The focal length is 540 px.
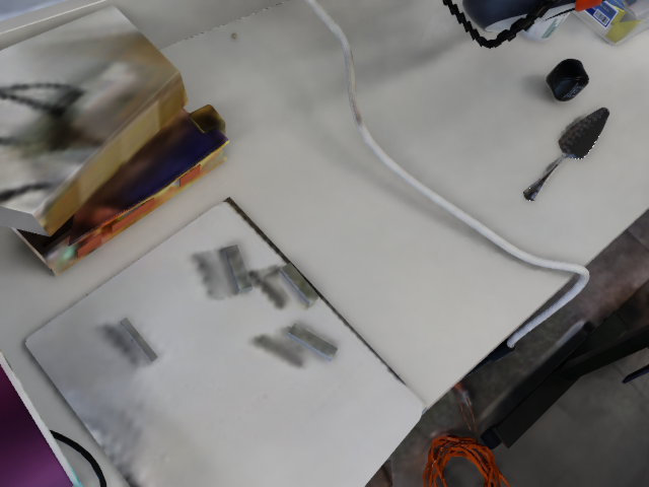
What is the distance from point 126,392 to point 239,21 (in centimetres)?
56.7

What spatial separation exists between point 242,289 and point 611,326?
4.430ft

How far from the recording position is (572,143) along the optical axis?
81.6cm

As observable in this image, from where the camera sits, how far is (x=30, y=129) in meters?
0.554

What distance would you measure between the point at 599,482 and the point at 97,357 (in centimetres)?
143.1

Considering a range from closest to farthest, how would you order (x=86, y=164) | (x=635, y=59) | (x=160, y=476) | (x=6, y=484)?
(x=6, y=484), (x=160, y=476), (x=86, y=164), (x=635, y=59)

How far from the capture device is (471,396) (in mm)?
1510

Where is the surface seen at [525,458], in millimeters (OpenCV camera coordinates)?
(540, 576, 1455)

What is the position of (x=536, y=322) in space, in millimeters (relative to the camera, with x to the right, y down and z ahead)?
(304, 112, 775)

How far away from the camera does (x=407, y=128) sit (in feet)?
2.560

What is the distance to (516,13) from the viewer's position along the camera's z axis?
22.13 inches

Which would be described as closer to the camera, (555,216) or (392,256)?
(392,256)

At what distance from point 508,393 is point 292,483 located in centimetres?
116.6

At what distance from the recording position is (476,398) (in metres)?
1.510

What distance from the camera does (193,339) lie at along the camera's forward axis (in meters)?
0.574

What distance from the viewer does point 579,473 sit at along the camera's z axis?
1.460m

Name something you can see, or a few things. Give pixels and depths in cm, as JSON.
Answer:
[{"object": "box", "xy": [64, 117], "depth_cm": 56.7}, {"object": "cable", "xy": [350, 76], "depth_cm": 68.1}, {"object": "stacked boxes", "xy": [162, 164], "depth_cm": 62.2}, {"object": "cake server", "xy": [580, 134], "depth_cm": 82.0}, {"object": "small grey rectangular block", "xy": [237, 266], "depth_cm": 61.0}]

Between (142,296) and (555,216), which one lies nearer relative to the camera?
(142,296)
